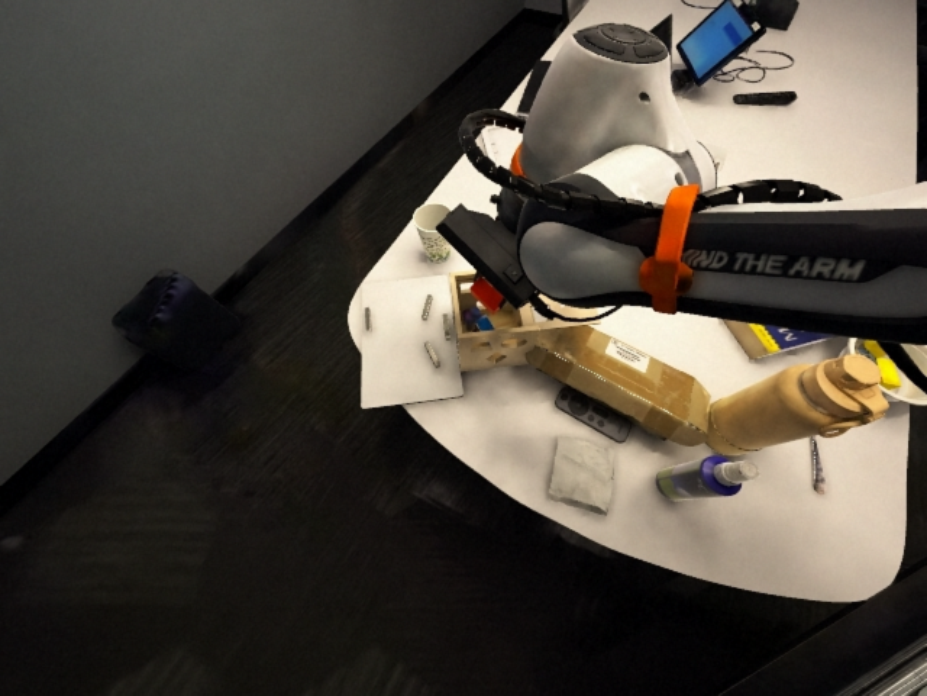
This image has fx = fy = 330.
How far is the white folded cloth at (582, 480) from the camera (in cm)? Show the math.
Actual span ≈ 11.0 cm
Endpoints: (578, 507), (588, 442)
Apparent span = √((588 - 578)² + (507 - 442)²) = 66 px
Depth = focal length · actual span / apparent span = 330 · 11.0 / 66 = 55.0 cm
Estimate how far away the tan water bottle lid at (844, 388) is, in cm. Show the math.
Actual span ≈ 8.3 cm
Endpoints: (835, 358), (857, 426)
Apparent span = √((857 - 835)² + (426 - 358)²) = 71 px
Depth = focal length · actual span / apparent span = 330 · 8.3 / 71 = 38.6 cm
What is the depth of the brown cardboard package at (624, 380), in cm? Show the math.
Actual span ≈ 12.5 cm
Endpoints: (609, 409), (641, 352)
Apparent span = √((641 - 609)² + (409 - 352)²) = 65 px
Depth = focal length · actual span / apparent span = 330 · 12.5 / 65 = 63.5 cm
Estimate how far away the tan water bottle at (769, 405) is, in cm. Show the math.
Actual span ≈ 9.6 cm
Endpoints: (760, 381), (783, 443)
Apparent span = √((783 - 760)² + (443 - 381)²) = 66 px
Depth = focal length · actual span / apparent span = 330 · 9.6 / 66 = 48.0 cm
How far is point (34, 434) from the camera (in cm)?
128.1
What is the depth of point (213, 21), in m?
1.214
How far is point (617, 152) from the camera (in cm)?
25.3
